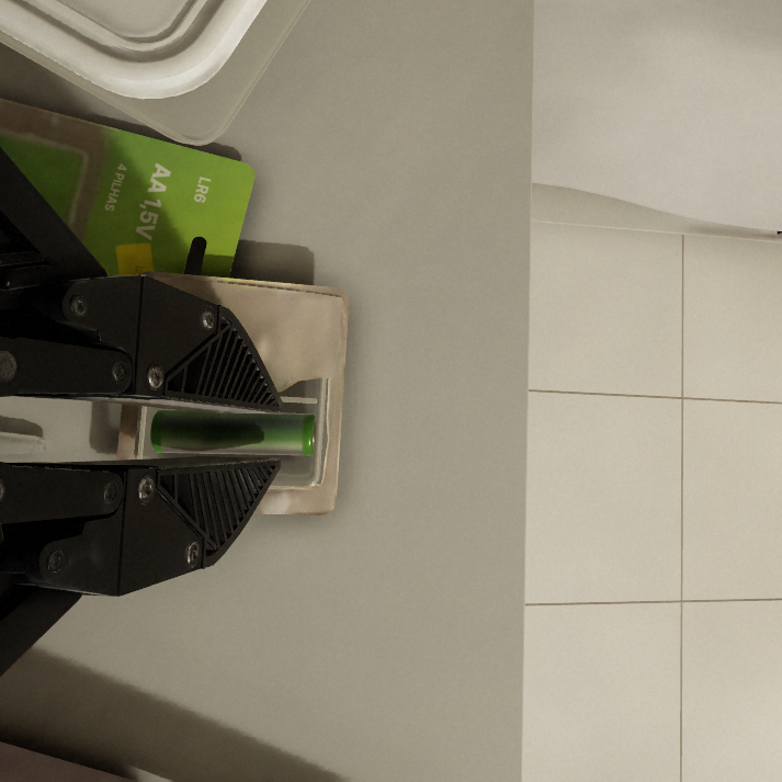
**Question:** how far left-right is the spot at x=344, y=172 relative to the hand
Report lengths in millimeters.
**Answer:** 23 millimeters right.

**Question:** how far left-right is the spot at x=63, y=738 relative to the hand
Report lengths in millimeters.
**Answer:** 57 millimeters left.

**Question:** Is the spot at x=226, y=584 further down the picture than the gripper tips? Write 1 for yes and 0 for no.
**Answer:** 1.

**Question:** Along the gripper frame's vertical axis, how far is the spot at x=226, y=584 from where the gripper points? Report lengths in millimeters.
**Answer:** 49 millimeters down.

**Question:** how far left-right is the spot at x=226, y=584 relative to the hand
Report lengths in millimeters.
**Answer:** 12 millimeters left.

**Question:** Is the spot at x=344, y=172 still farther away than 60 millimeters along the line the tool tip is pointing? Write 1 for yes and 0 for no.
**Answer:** 0

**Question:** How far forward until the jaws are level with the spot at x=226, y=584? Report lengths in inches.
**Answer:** 0.7 inches.

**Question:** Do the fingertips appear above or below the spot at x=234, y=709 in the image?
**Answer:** Above.

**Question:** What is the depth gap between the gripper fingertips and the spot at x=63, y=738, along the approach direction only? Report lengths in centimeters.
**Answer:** 0.6 centimeters.

